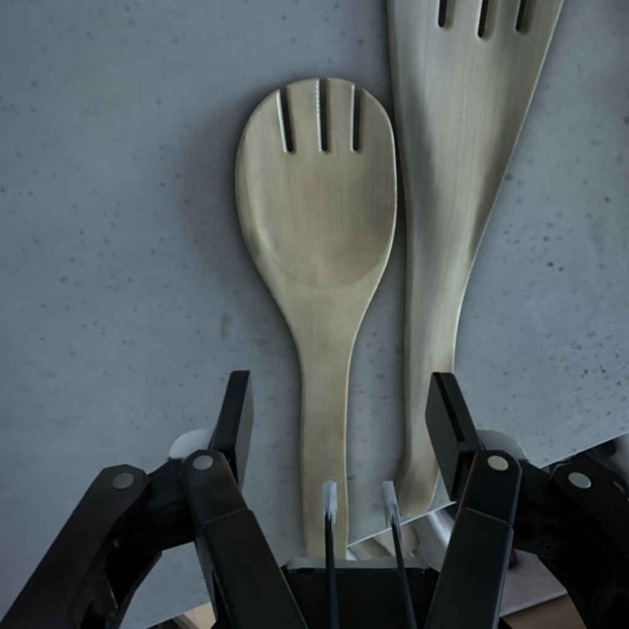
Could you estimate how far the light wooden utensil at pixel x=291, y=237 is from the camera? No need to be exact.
Around 8 in
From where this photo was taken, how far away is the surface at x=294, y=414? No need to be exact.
Around 10 in
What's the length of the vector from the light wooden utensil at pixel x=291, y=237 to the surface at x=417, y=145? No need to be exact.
Around 2 in
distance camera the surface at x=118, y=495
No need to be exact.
Around 5 in
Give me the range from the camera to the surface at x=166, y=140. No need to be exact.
Around 7 in
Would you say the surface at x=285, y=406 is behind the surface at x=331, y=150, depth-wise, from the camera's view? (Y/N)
Y
